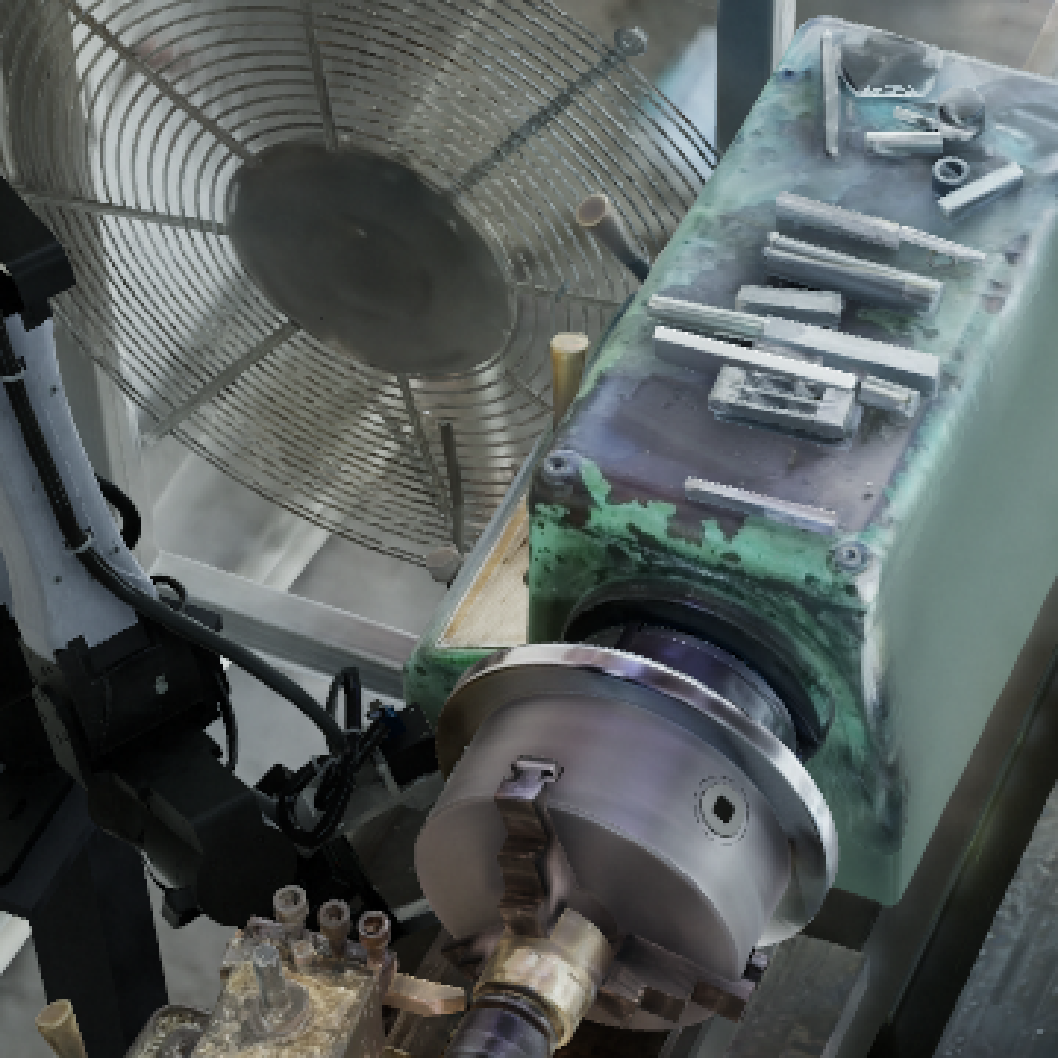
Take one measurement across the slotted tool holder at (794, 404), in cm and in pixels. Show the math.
Physical size ≈ 7.4 cm
Opposite edges: (711, 393), (859, 423)
Size in pixels = √((859 - 711)² + (423 - 393)²) = 151 px
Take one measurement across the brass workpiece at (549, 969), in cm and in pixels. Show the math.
Physical size ≈ 5.2 cm
Opposite edges: (499, 938), (593, 996)
Size in pixels = √((593 - 499)² + (996 - 938)²) = 110 px
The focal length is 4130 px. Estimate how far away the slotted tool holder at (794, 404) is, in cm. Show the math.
Depth = focal length · physical size / size in pixels = 4130 · 7.4 / 151 = 202.4 cm
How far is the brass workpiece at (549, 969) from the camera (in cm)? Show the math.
Depth = focal length · physical size / size in pixels = 4130 · 5.2 / 110 = 195.2 cm
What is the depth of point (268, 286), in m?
2.979
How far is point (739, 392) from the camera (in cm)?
203.9
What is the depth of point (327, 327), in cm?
299.0
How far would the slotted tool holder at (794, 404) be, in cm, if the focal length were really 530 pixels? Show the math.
Depth = focal length · physical size / size in pixels = 530 · 7.4 / 151 = 26.0 cm
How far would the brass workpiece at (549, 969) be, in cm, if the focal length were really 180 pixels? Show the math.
Depth = focal length · physical size / size in pixels = 180 · 5.2 / 110 = 8.5 cm
